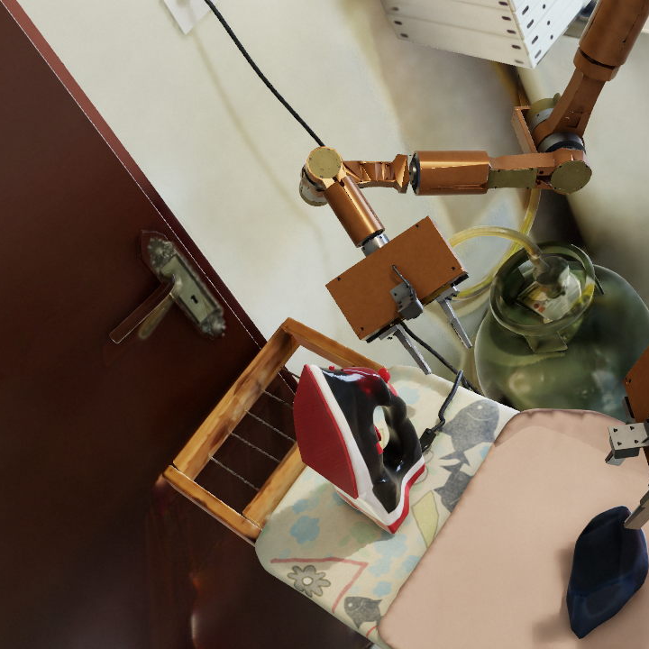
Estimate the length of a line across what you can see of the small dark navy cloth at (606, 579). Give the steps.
True size ≈ 13.1 cm
Edges: (599, 625), (620, 505)
Size in the image = √((620 - 599)² + (625 - 505)²) = 122 px
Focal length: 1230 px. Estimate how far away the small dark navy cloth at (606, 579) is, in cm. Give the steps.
Depth = focal length × true size / size in the image = 1230 × 13.1 / 122 = 132.1 cm
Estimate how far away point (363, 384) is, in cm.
138.5
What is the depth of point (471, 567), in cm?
141.3
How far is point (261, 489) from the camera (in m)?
1.63
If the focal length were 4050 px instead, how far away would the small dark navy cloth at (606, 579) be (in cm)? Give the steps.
Depth = focal length × true size / size in the image = 4050 × 13.1 / 122 = 434.9 cm
